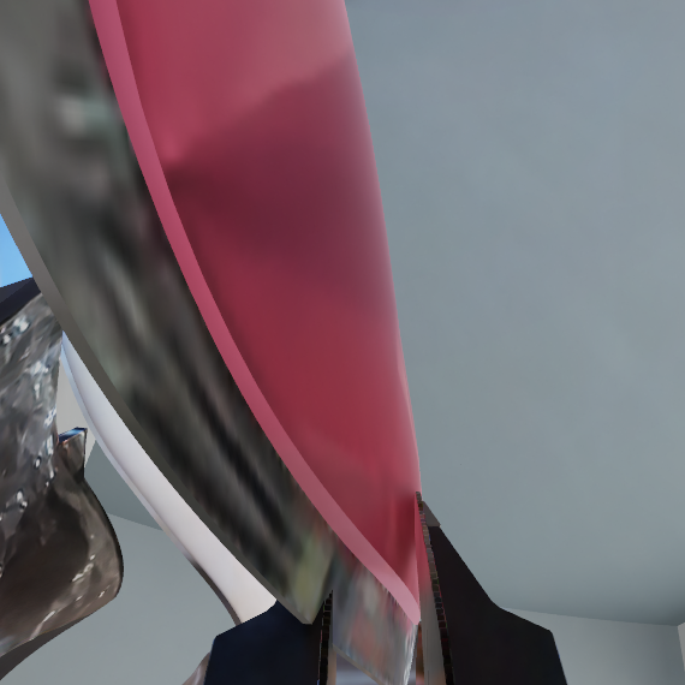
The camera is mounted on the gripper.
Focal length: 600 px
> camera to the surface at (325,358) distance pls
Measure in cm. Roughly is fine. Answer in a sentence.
The picture puts the surface at (325,358) at a depth of 6 cm.
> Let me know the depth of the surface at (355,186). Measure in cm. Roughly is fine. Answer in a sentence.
Seen from the camera, the surface at (355,186) lies at a depth of 8 cm.
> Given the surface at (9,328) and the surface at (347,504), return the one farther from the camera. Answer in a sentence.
Between the surface at (9,328) and the surface at (347,504), the greater distance from the camera belongs to the surface at (9,328).
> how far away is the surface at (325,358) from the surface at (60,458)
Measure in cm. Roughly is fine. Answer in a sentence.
A string stretched from the surface at (60,458) to the surface at (325,358) would measure 23 cm.
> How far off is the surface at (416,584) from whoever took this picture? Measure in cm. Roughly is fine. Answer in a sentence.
The surface at (416,584) sits 9 cm from the camera.
